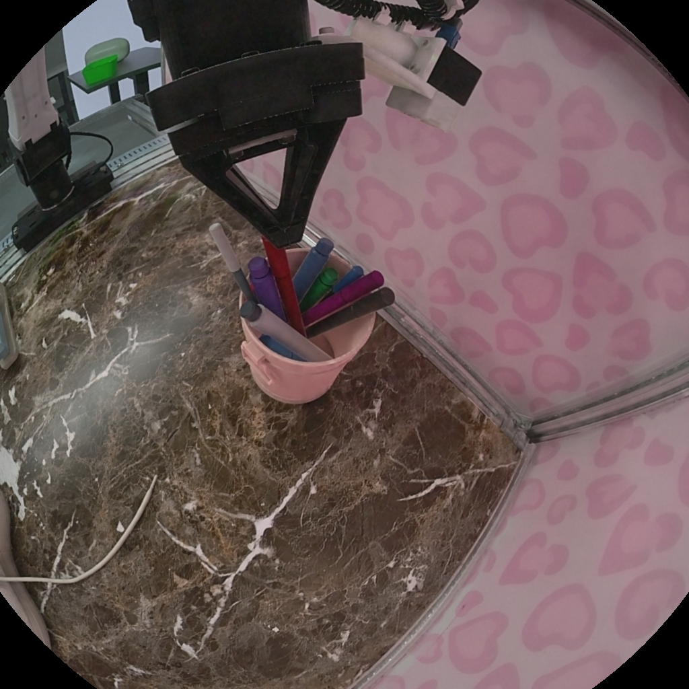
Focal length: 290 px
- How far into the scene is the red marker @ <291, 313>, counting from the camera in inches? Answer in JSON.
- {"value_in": 8.3}
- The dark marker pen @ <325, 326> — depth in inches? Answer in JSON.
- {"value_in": 9.1}
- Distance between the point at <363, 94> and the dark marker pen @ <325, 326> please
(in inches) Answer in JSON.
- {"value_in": 10.6}
